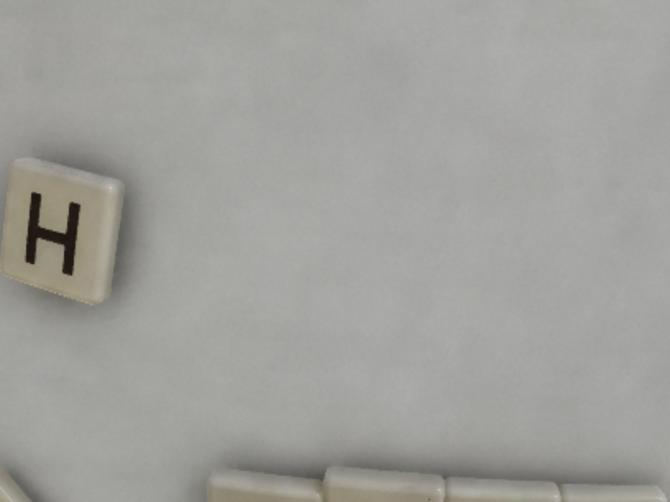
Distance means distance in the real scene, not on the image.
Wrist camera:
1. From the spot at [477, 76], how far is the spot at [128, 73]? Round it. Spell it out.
Two inches
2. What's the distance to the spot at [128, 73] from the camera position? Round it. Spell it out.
Four inches
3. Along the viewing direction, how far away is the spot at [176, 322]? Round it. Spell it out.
Four inches
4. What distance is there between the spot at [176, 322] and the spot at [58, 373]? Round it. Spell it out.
One inch
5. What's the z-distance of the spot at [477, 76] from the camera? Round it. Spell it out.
Three inches
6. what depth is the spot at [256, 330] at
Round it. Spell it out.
Four inches
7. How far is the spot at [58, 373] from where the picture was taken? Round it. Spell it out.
Four inches
